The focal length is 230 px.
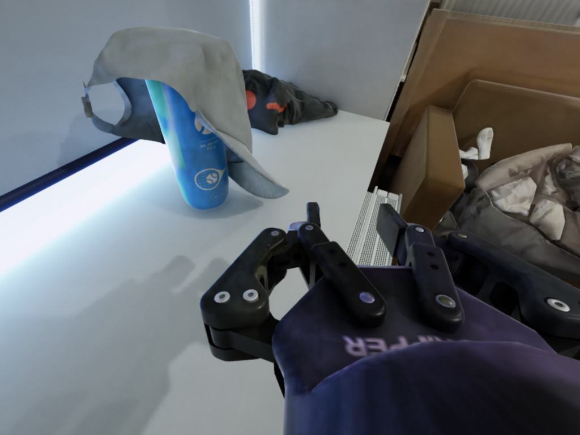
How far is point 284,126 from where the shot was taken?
1.959ft

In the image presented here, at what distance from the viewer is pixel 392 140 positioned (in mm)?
1280

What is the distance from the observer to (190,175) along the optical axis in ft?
1.02

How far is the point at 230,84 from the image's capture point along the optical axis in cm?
25.1

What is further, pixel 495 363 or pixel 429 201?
pixel 429 201

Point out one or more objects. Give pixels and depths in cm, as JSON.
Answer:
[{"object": "grey cap", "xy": [200, 73], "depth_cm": 22.2}]

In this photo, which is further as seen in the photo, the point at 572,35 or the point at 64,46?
the point at 572,35

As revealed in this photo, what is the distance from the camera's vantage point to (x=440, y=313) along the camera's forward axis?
0.07 meters

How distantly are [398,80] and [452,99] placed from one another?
678mm

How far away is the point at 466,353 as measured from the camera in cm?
3.9

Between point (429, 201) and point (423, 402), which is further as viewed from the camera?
point (429, 201)

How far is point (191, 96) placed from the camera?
221 mm

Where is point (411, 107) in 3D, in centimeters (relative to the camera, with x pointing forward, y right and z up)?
(115.4, 59.9, 54.1)

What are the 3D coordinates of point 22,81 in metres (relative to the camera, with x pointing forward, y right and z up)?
(0.276, -0.315, 0.160)

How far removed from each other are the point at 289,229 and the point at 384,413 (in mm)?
105

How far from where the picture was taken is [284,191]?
0.33 meters

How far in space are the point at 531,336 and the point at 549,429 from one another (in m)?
0.06

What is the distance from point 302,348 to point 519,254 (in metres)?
0.94
